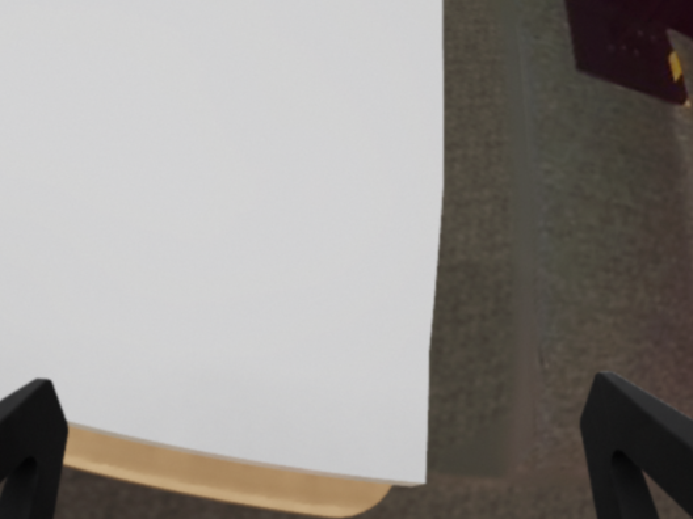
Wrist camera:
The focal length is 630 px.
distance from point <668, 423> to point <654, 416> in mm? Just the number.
3

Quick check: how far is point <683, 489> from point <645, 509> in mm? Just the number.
21

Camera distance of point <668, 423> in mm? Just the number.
84

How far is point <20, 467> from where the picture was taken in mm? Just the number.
96

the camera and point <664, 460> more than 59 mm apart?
Yes

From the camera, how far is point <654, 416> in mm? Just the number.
87

